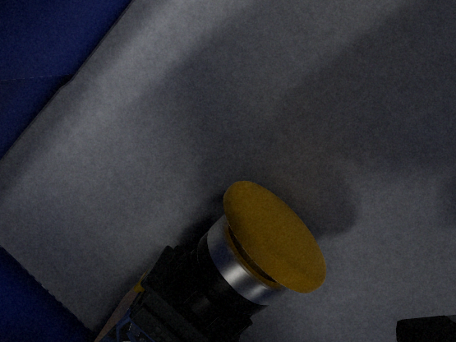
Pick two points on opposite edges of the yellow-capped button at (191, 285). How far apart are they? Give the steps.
Real size: about 3.6 cm
Edge pixels: (160, 252), (239, 337)
Size in pixels = sqrt((239 - 160)^2 + (337 - 252)^2) = 116 px
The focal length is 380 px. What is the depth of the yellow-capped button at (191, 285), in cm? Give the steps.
Depth = focal length * real size / size in pixels = 380 * 3.6 / 116 = 11.8 cm
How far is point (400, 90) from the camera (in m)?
0.122
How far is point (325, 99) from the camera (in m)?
0.126
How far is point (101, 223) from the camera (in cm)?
14.8
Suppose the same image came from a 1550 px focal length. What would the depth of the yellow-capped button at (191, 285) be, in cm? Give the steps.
Depth = focal length * real size / size in pixels = 1550 * 3.6 / 116 = 48.1 cm
